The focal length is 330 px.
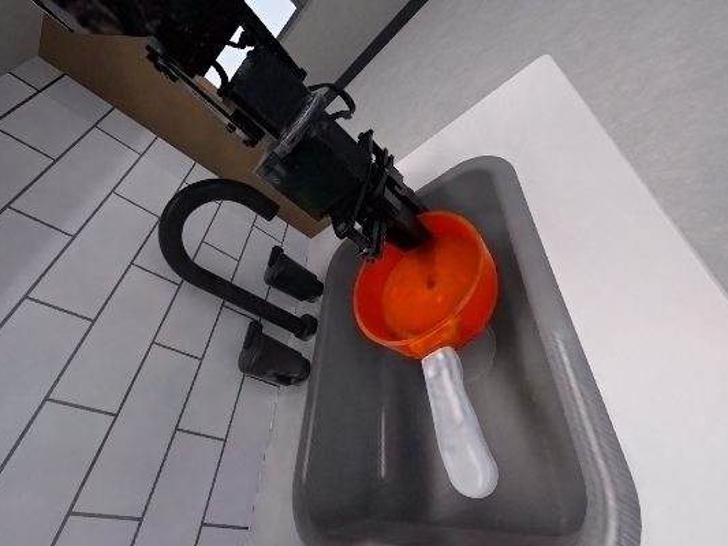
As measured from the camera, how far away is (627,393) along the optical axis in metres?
0.12

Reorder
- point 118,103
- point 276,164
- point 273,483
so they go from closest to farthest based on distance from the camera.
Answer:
point 276,164, point 273,483, point 118,103

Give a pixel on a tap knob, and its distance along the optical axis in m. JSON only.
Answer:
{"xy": [283, 276], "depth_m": 0.277}

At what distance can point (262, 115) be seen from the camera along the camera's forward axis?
0.15 metres

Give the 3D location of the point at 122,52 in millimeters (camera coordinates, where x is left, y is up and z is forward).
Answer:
(184, 167, 234)

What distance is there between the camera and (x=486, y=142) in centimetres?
24.7

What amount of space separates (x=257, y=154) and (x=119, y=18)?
0.20 meters

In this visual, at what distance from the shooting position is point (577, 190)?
0.18 metres

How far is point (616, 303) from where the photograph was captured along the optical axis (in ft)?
0.46

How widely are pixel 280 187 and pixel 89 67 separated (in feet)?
0.68

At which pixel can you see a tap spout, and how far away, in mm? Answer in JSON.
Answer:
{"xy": [182, 202], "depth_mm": 203}

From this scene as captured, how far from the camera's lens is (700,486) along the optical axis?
0.10 metres

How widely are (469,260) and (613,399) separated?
0.317 feet

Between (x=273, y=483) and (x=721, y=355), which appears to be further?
(x=273, y=483)

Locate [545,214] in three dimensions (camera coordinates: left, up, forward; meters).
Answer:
(-0.097, 0.032, 0.183)

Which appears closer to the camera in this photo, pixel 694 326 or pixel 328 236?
pixel 694 326

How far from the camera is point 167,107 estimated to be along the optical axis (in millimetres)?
266

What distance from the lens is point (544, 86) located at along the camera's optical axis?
23.4 cm

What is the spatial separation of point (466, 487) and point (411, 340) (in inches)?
2.82

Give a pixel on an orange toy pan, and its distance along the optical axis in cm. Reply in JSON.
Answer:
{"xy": [459, 288], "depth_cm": 19.5}
